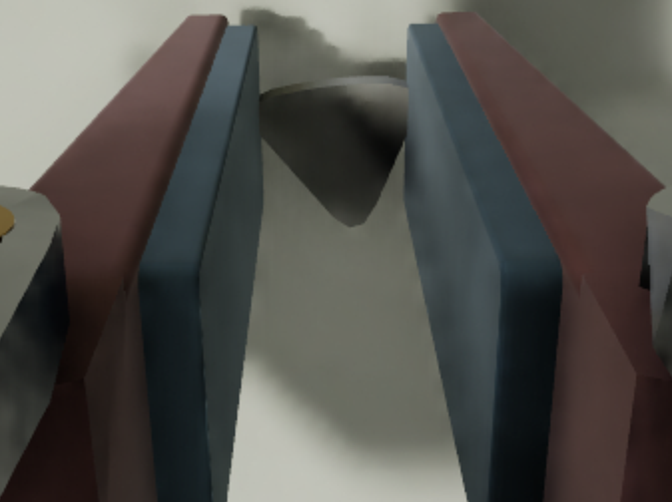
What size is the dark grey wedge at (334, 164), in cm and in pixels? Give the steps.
Actual size ~ 1.5 cm
Edges: (334, 78), (334, 217)
Apparent size = 217 - 78 = 139 px
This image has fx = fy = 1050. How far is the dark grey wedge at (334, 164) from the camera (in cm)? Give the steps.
Distance from the camera = focal length * actual size / apparent size = 1050 * 1.5 / 139 = 11.3 cm
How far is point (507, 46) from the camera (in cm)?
9.1
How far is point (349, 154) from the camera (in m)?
0.11
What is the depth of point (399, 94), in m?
0.10
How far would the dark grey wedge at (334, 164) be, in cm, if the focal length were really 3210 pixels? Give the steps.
Distance from the camera = focal length * actual size / apparent size = 3210 * 1.5 / 139 = 34.6 cm
